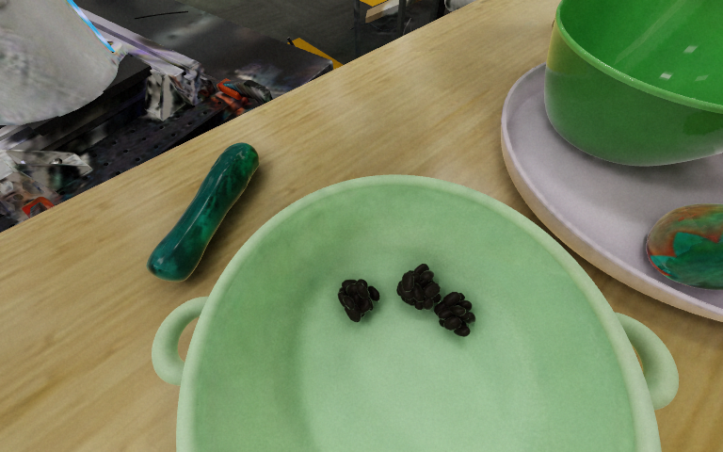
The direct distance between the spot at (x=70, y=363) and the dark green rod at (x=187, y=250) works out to 83 mm.
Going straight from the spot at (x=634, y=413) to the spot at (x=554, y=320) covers 38 mm.
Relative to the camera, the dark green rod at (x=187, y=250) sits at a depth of 149 mm.
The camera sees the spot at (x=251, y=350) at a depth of 120 mm.
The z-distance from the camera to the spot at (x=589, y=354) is 99 mm.
